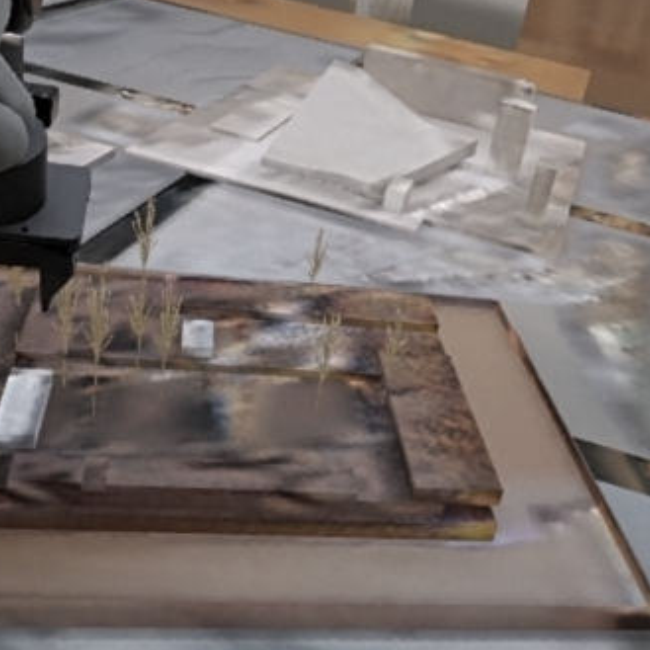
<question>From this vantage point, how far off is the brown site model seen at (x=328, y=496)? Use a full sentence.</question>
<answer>The camera sees the brown site model seen at (x=328, y=496) at a depth of 0.677 meters.</answer>
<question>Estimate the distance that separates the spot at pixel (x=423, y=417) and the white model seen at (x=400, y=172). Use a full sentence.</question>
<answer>Measured point to point, the spot at pixel (x=423, y=417) and the white model seen at (x=400, y=172) are 0.586 meters apart.</answer>
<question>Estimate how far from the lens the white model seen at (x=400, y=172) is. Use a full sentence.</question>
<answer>The scene depth at the white model seen at (x=400, y=172) is 1.272 meters.</answer>
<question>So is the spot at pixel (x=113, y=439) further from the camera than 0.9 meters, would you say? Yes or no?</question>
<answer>no</answer>
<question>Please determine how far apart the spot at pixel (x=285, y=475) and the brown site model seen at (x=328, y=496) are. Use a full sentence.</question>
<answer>Between the spot at pixel (x=285, y=475) and the brown site model seen at (x=328, y=496), the distance is 0.034 meters.</answer>
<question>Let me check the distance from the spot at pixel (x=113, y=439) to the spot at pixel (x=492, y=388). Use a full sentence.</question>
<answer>Taking depth into account, the spot at pixel (x=113, y=439) and the spot at pixel (x=492, y=388) are 0.359 meters apart.</answer>
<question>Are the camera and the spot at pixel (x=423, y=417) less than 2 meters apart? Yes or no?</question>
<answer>yes</answer>
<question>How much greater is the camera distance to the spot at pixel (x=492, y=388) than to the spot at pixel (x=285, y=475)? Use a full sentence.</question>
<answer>The depth of the spot at pixel (x=492, y=388) exceeds that of the spot at pixel (x=285, y=475) by 0.203 meters.</answer>
